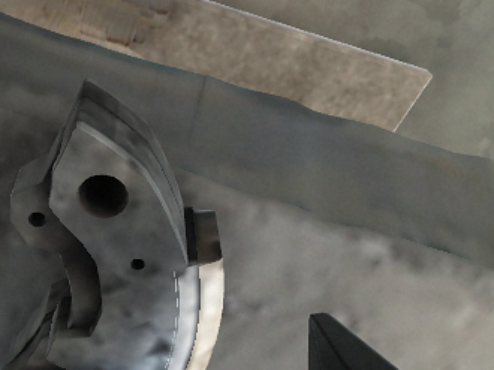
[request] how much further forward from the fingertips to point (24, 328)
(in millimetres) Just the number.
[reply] 30
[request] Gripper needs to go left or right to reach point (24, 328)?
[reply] left
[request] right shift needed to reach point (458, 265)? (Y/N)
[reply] Y
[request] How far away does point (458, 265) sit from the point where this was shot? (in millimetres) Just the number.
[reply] 142
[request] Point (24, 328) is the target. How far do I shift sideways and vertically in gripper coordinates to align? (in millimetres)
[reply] left: 26 and down: 18
